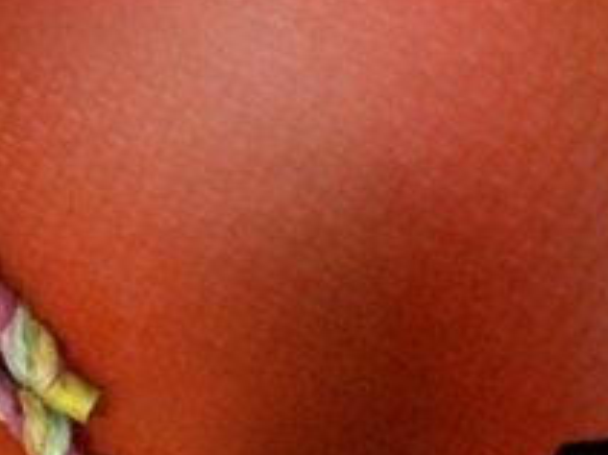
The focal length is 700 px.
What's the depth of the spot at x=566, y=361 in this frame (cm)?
19.3 cm
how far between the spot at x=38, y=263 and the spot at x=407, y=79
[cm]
12.2 cm
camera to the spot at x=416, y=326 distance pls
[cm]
19.5 cm
